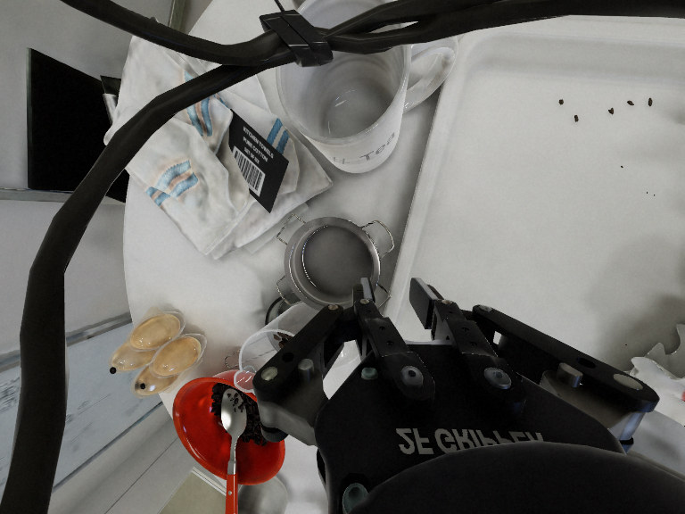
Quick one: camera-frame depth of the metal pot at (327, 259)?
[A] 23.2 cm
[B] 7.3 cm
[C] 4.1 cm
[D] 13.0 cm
A
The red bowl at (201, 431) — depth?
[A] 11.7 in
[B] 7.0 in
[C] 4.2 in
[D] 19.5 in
A
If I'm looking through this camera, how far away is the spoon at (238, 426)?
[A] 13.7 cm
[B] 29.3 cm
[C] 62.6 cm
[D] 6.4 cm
B
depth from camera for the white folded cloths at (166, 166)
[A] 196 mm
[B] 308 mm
A
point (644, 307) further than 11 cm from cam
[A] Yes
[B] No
A
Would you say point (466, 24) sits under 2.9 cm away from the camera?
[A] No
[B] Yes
A
